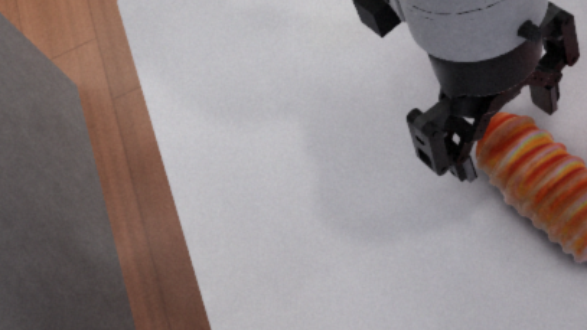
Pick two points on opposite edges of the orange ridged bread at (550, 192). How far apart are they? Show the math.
Physical size: about 6.2 cm
Endpoints: (529, 218), (581, 158)
Size in pixels = sqrt((581 - 529)^2 + (218 - 158)^2) = 79 px
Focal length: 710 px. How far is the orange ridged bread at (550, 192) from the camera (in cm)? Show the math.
Depth = focal length * physical size / size in pixels = 710 * 6.2 / 79 = 55.7 cm
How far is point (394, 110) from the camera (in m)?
0.661
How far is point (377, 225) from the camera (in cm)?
61.9
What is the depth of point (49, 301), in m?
1.164
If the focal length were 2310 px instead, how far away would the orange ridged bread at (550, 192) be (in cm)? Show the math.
Depth = focal length * physical size / size in pixels = 2310 * 6.2 / 79 = 181.3 cm
